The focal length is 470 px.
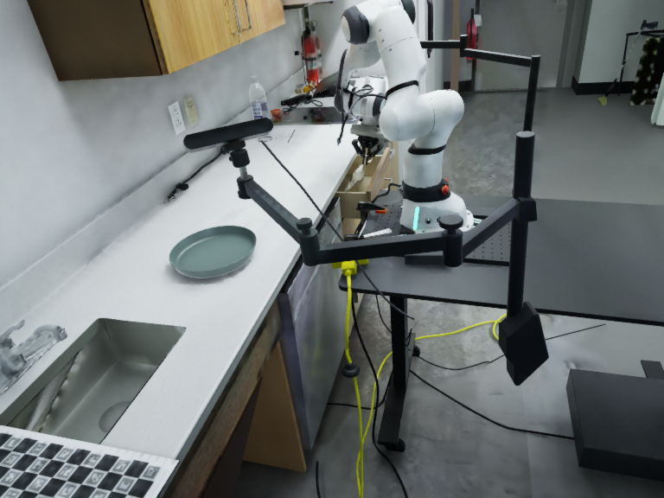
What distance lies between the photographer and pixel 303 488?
65.46 inches

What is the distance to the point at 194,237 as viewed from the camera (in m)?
1.440

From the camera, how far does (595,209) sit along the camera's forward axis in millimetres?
1572

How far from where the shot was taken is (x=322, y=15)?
3126mm

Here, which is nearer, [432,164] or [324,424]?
[432,164]

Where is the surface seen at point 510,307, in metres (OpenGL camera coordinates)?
(0.388, -0.127, -1.024)

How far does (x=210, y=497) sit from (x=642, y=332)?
6.609 ft

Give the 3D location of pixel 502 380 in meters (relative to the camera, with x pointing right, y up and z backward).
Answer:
(0.716, -0.553, -1.975)

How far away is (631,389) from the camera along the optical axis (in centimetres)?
174.1

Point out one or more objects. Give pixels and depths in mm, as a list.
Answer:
- fire extinguisher [310, 42]: 2918 mm
- clear water bottle [256, 92]: 2106 mm
- grey-green oval dish [223, 245]: 1415 mm

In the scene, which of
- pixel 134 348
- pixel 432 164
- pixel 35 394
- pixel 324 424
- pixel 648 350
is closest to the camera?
pixel 35 394

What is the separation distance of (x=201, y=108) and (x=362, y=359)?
131.3 centimetres

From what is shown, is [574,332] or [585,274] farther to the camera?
[574,332]

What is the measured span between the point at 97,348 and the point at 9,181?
474 mm

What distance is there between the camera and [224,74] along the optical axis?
2167 millimetres

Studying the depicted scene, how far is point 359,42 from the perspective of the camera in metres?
1.352

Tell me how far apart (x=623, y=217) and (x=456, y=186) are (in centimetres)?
210.8

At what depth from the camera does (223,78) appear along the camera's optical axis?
216.2cm
